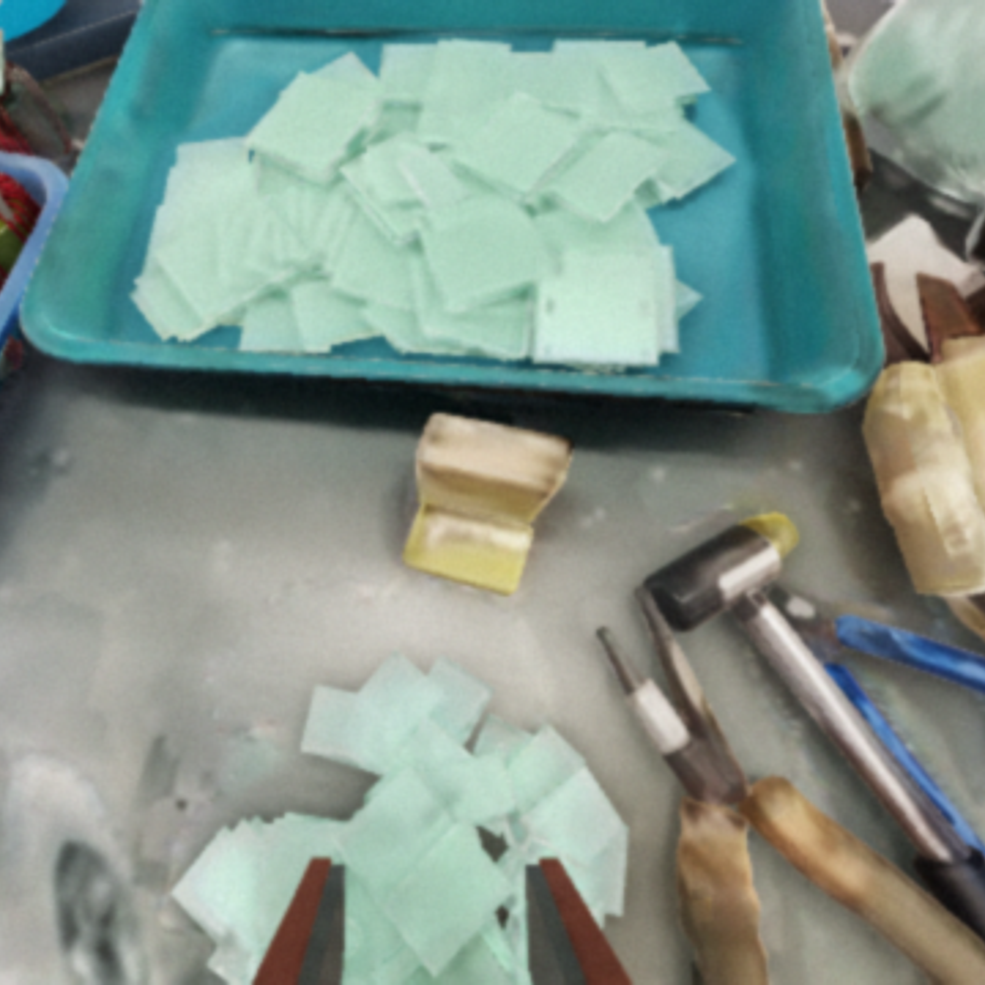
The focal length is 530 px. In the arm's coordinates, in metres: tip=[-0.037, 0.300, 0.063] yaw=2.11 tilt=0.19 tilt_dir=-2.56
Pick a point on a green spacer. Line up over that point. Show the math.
Green spacer: at (466, 901)
Spot straight below the gripper: (430, 816)
Error right in the picture ≈ 0.011 m
Error up in the picture ≈ -0.022 m
Picture right, in the arm's axes = (cos(yaw), sin(yaw)) = (cos(2.11), sin(2.11)) = (-0.513, 0.858)
Picture up, in the arm's axes = (-sin(yaw), cos(yaw)) = (-0.858, -0.513)
Move = error right × picture right + error up × picture up = 0.011 × (-0.513, 0.858) + (-0.022) × (-0.858, -0.513) = (0.013, 0.021) m
Target = tip + move = (-0.037, 0.300) + (0.013, 0.021) = (-0.024, 0.321) m
Length of the move = √(0.013² + 0.021²) = 0.025 m
Lined up already (within 0.02 m)? 0.025 ≥ 0.02, so no
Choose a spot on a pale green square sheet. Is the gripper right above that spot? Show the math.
Pale green square sheet: at (586, 187)
Spot straight below the gripper: (430, 816)
Error right in the picture ≈ 0.074 m
Error up in the picture ≈ 0.255 m
Picture right, in the arm's axes = (cos(yaw), sin(yaw)) = (cos(2.11), sin(2.11)) = (-0.513, 0.858)
Picture up, in the arm's axes = (-sin(yaw), cos(yaw)) = (-0.858, -0.513)
Move = error right × picture right + error up × picture up = 0.074 × (-0.513, 0.858) + 0.255 × (-0.858, -0.513) = (-0.257, -0.067) m
Target = tip + move = (-0.037, 0.300) + (-0.257, -0.067) = (-0.294, 0.233) m
Length of the move = √((-0.257)² + (-0.067)²) = 0.266 m
Lined up (within 0.02 m)? 0.266 ≥ 0.02, so no
